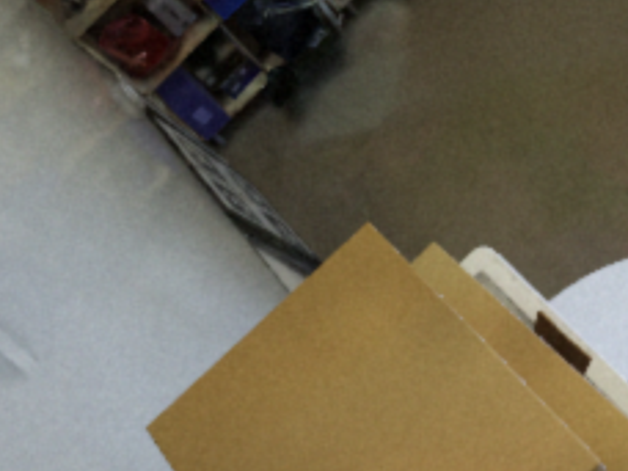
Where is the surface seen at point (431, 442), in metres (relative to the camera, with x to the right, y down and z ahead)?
(0.081, 0.143, 0.559)

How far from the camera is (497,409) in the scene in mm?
549

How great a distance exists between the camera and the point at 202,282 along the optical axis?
5.492 feet

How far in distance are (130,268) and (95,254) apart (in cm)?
9.1

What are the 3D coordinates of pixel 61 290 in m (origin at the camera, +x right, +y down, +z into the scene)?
(-0.319, 0.072, 1.110)

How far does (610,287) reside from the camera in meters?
1.716

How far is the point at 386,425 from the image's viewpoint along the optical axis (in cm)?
57.7

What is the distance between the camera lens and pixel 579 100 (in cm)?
270.6

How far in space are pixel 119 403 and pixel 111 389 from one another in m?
0.022

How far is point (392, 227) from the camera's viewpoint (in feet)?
9.415

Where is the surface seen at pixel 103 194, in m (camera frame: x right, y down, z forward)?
(-0.389, -0.076, 1.620)

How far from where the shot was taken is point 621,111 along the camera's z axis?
262.2cm

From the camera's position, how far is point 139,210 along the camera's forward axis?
5.675 ft

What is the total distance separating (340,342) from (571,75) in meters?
2.386

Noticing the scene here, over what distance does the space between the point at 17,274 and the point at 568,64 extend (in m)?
2.211

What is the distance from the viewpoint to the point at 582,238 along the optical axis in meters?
2.531
